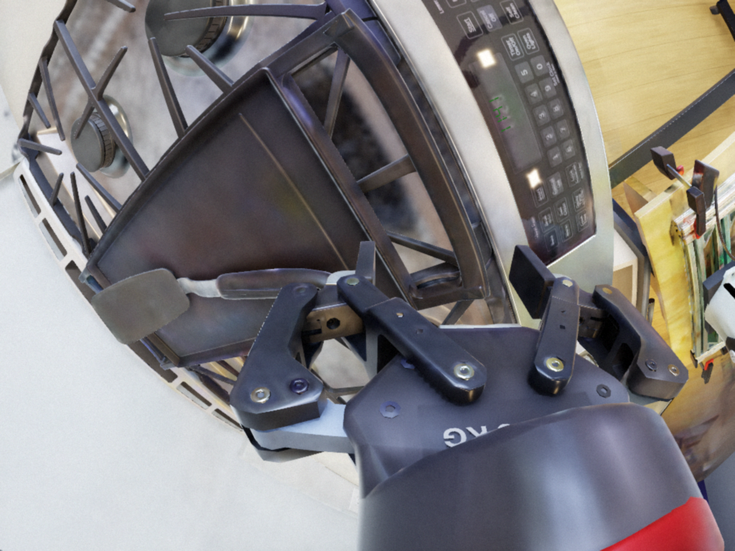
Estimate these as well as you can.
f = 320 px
What's the planar correction from the current tool axis to the spot at (138,270)? Use inches. Roughly is fine. Leave out the unit. Count left and up as positive. Answer: [13, -3]
Please say if the spatula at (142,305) is on the left or right of the tool. Answer: left
sideways offset the spot at (140,74) vs gripper
Use inches. Roughly is fine. Leave out the unit. Use signs: + is left. Answer: 13
How far would the fingers have to move in a straight line to touch the griddle seen at (202,209)? Use inches. Roughly is fine. Leave out the unit. Answer: 8
Where does the spot at (383,247) sit, left or right, with respect to the gripper? Answer: left
